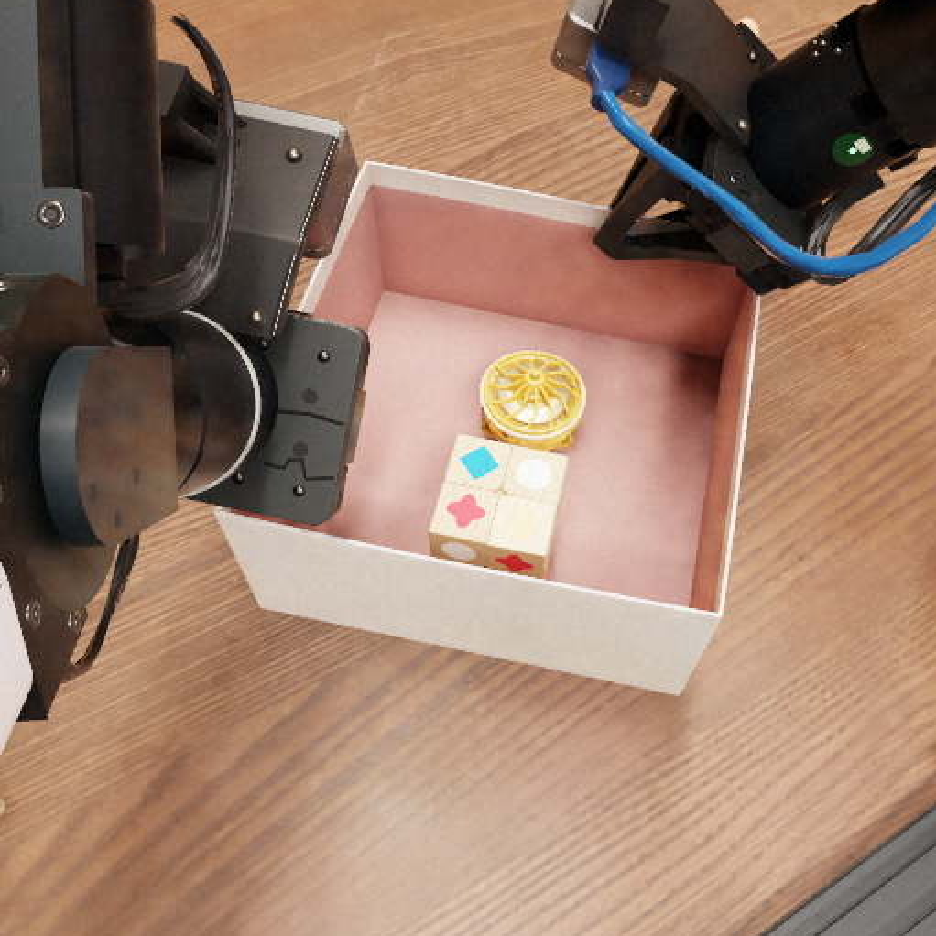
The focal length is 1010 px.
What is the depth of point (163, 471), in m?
0.20
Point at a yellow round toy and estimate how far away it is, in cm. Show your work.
Location: (526, 391)
Edges: (480, 389), (583, 409)
Size in the image = √((583 − 480)² + (409 − 389)²) = 105 px
Actual size ≈ 5.1 cm
Distance = focal length × actual size / size in the image = 1010 × 5.1 / 105 = 49.1 cm
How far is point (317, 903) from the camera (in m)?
0.44
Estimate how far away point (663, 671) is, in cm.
41.9
